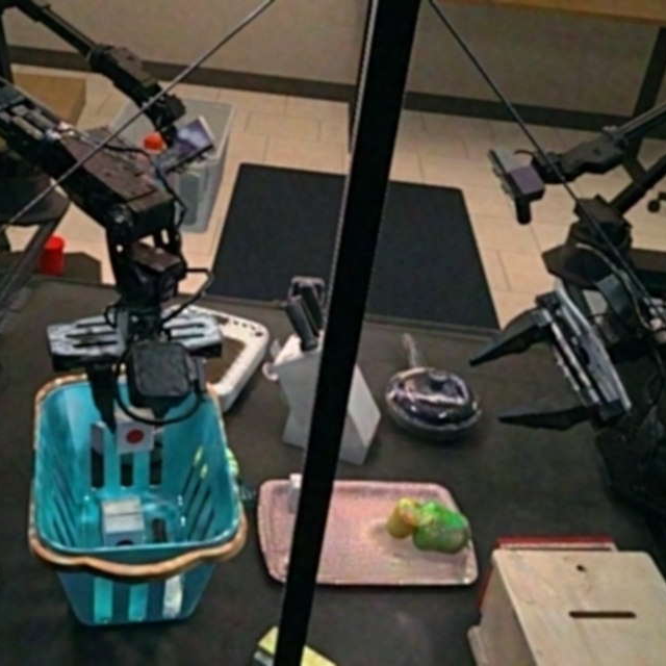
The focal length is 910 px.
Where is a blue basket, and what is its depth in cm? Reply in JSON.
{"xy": [59, 405], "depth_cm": 92.9}
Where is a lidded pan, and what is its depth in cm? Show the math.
Position in the image: (431, 407)
Edge pixels: (388, 397), (478, 397)
Span in pixels = 478 - 388 = 90 px
Real span ≈ 11.4 cm
Distance from the camera = focal length * real span / span in pixels = 910 * 11.4 / 90 = 115.3 cm
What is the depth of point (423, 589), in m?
0.92
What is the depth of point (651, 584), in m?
0.80
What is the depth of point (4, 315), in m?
1.28
